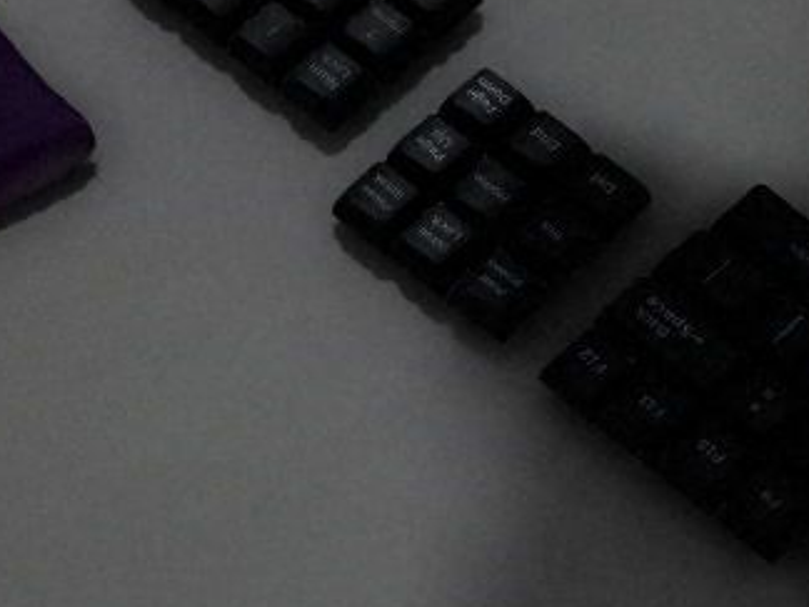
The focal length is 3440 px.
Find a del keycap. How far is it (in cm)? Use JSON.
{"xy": [610, 201], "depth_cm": 81.8}
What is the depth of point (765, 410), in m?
0.79
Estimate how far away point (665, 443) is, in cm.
78.9
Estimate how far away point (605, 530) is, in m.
0.79
